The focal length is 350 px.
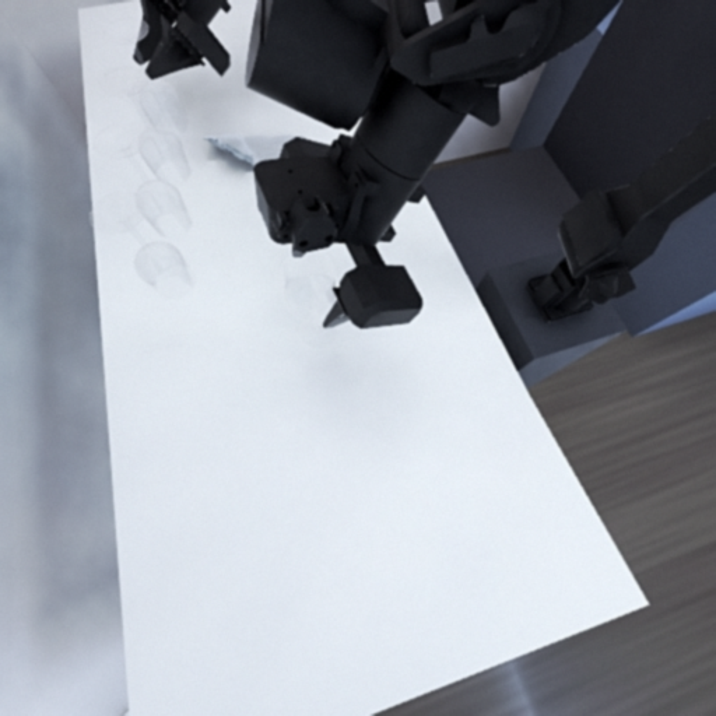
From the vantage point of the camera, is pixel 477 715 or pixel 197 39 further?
pixel 477 715

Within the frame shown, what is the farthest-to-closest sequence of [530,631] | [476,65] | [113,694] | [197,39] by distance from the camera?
[113,694]
[197,39]
[530,631]
[476,65]

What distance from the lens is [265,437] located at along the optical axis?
40.8 centimetres

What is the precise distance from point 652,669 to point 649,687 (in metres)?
0.042

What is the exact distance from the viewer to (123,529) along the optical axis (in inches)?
14.60

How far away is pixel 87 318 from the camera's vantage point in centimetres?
76.4

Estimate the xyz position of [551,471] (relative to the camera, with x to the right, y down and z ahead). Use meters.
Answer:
(0.219, 0.129, 0.402)

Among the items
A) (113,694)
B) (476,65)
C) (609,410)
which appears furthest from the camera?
(609,410)

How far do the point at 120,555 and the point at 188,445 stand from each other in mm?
121

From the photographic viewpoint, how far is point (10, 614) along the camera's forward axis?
16.89 inches

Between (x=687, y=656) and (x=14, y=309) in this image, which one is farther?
(x=687, y=656)

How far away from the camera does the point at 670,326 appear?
1289 mm

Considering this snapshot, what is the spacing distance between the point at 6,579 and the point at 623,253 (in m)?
0.785

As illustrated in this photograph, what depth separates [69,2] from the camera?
2.610ft

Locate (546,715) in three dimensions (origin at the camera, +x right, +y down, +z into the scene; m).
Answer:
(0.470, 0.894, 0.887)

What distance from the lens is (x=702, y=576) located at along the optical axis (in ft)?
3.296

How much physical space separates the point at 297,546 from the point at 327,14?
0.414m

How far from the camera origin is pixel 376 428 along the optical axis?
0.414 m

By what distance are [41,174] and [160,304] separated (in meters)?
0.593

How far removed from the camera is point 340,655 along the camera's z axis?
1.106 ft

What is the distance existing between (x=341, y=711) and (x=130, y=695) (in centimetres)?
19.3

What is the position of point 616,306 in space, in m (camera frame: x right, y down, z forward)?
(0.943, -0.187, 1.296)
